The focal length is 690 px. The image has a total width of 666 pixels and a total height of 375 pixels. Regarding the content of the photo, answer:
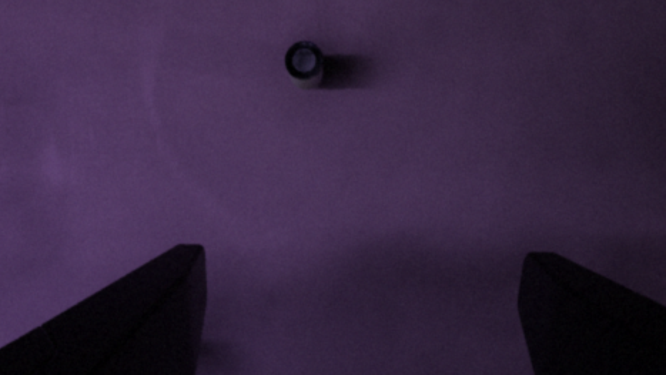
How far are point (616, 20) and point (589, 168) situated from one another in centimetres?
3.3

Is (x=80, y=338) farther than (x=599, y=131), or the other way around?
(x=599, y=131)

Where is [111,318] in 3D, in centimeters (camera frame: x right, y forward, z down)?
(-2.5, 7.6, 1.5)

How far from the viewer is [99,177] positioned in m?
0.156

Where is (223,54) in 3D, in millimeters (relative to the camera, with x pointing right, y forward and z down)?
(-25, 155, -30)

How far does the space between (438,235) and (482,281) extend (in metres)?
0.014

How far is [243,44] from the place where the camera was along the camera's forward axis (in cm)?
15.5

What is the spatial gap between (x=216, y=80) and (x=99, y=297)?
0.082m

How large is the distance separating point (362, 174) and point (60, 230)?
2.79 inches

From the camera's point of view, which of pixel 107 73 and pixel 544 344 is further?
pixel 107 73

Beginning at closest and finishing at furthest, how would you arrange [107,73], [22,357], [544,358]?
[22,357] → [544,358] → [107,73]

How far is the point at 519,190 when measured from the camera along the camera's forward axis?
0.158 m

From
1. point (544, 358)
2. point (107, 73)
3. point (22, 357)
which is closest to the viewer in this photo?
point (22, 357)

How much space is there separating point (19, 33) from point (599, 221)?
0.139m

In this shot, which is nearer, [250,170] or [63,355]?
[63,355]

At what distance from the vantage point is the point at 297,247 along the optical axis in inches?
6.19

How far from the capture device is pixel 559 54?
0.157m

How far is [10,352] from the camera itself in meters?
0.067

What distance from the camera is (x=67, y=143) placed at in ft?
0.510

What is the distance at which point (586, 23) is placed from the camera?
6.16 inches

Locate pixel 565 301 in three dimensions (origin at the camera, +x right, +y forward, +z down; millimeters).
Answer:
(30, 92, 15)

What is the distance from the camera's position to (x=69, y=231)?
15.6 centimetres

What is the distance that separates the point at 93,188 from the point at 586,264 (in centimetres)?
11.4
